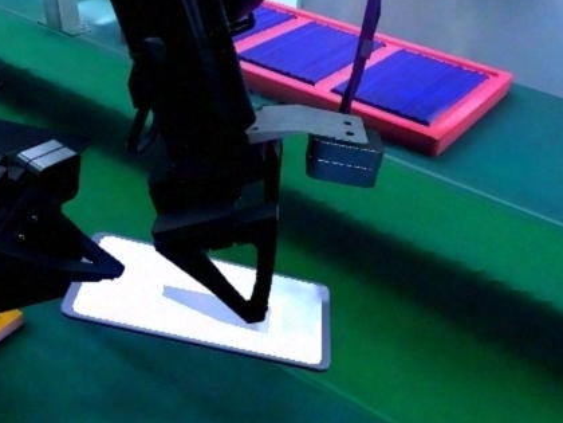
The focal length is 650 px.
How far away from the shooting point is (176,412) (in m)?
0.52

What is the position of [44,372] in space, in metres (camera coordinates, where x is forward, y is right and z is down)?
(0.551, -0.200, 0.137)

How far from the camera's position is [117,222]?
29.12 inches

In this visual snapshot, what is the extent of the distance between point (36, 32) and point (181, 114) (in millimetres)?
938

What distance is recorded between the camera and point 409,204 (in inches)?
31.75

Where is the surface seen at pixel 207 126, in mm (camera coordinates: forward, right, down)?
(366, -40, -45)

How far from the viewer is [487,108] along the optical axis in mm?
1028

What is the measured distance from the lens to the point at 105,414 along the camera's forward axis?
519mm

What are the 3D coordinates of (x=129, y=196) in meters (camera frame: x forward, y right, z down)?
(0.783, -0.179, -0.015)

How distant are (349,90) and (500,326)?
0.34m

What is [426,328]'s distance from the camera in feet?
2.05

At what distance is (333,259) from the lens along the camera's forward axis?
2.318ft

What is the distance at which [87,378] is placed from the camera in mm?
549

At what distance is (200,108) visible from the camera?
361 millimetres
